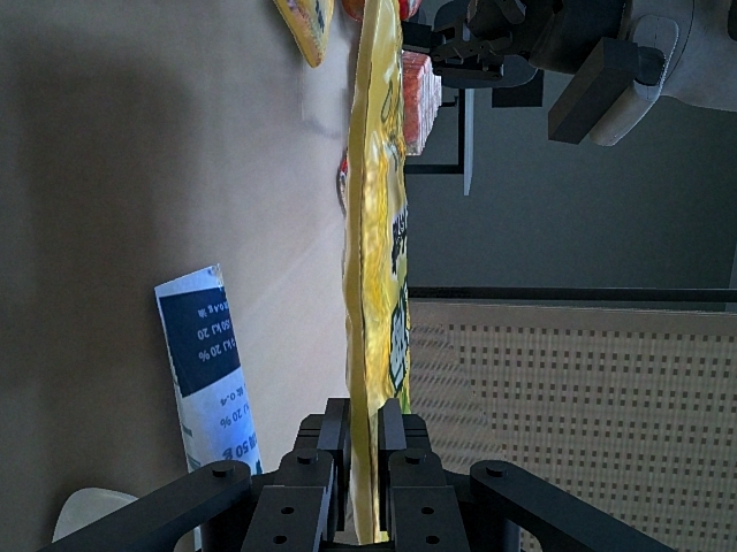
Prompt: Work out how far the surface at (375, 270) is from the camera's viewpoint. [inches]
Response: Roughly 7.0 inches.

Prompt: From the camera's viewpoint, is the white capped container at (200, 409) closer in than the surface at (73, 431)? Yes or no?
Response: No

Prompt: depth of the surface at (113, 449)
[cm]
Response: Estimated at 26.6 centimetres.

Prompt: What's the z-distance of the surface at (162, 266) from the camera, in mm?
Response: The camera is 302 millimetres from the surface at (162, 266).

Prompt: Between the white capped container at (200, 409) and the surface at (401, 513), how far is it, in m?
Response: That's roughly 0.209 metres.

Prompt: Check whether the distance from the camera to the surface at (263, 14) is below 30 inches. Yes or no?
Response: Yes

